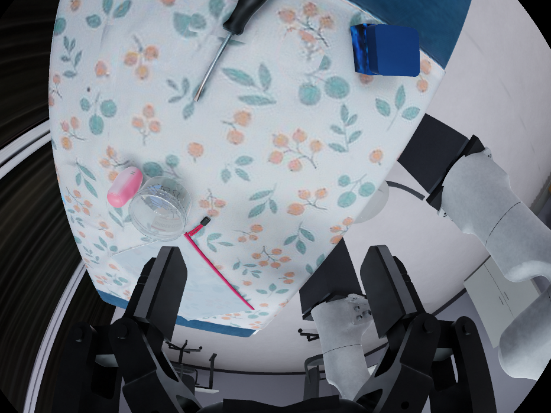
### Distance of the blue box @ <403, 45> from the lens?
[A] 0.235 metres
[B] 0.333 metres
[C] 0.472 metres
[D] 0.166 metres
[D] 0.166 metres

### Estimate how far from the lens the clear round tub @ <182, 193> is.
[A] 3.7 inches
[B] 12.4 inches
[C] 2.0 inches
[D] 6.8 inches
[B] 12.4 inches

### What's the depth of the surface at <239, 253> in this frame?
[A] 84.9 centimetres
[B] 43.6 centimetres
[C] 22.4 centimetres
[B] 43.6 centimetres

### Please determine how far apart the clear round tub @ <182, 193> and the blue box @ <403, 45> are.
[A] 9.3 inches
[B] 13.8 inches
[B] 13.8 inches

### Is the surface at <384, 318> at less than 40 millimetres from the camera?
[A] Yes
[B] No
[B] No

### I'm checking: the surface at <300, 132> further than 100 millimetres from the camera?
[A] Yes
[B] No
[A] Yes

